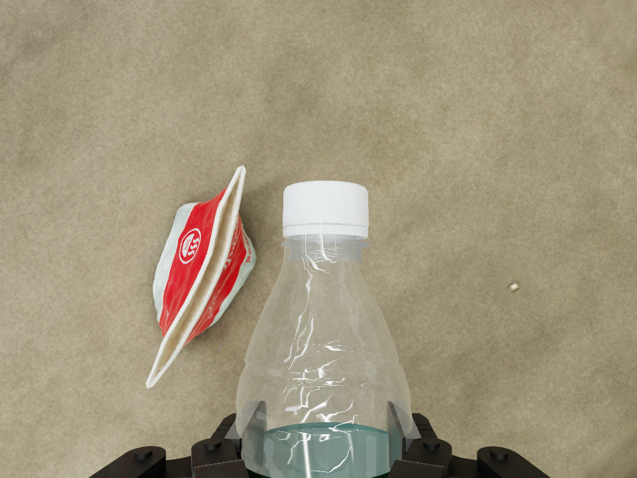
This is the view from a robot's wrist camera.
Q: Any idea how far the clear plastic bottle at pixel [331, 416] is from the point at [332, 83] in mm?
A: 373
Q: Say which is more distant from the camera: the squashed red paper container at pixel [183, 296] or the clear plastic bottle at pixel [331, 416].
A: squashed red paper container
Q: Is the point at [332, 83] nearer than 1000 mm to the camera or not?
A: Yes.
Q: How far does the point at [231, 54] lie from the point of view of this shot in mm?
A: 446
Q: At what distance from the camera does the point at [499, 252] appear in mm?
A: 449
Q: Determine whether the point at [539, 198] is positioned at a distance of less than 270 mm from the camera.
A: No.
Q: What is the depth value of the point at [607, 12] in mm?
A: 463
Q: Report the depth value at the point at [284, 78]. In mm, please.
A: 447
